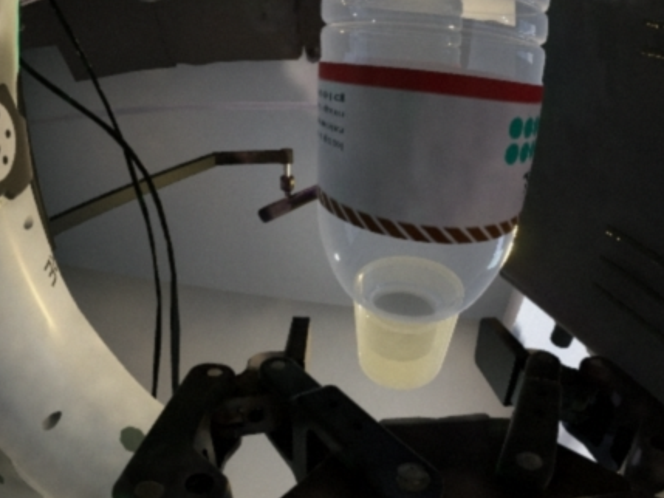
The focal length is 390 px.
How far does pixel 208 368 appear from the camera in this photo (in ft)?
0.35

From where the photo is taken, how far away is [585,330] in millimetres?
145

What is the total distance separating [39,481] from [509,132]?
0.28 meters

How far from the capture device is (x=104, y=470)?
17.1cm

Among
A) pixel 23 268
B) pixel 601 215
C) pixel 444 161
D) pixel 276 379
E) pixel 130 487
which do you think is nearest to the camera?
pixel 130 487

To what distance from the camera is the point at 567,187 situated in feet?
0.48

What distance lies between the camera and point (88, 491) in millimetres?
165

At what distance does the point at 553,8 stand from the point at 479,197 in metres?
0.12

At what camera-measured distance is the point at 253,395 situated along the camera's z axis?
0.10 metres

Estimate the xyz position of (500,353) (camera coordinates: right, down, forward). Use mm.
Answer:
(63, 39, 134)

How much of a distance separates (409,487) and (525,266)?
0.479ft

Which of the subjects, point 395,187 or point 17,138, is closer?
point 395,187

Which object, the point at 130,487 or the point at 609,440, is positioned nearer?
the point at 130,487

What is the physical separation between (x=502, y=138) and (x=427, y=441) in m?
0.07

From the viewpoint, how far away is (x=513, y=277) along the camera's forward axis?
18.7 centimetres

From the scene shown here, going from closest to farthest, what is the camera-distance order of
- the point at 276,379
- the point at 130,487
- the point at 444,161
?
the point at 130,487
the point at 444,161
the point at 276,379

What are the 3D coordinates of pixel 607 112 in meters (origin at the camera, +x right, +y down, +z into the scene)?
(0.106, -0.053, 0.119)

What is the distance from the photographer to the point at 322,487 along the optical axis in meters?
0.07

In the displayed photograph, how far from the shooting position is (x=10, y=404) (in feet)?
0.48

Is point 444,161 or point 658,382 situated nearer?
point 444,161

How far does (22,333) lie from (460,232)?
205mm

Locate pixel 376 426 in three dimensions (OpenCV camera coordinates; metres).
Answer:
(0.010, 0.038, 0.079)

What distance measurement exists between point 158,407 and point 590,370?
0.799ft
